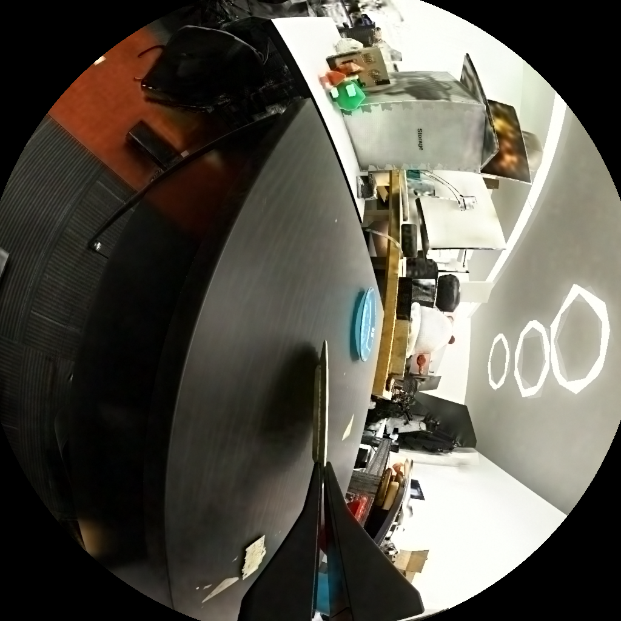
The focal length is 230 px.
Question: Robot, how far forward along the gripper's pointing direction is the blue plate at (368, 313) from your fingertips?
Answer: About 23.6 centimeters along the axis.

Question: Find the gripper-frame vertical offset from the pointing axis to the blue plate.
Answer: Move 3.4 centimeters up.

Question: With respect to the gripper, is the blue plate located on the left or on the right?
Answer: It's right for the blue plate.

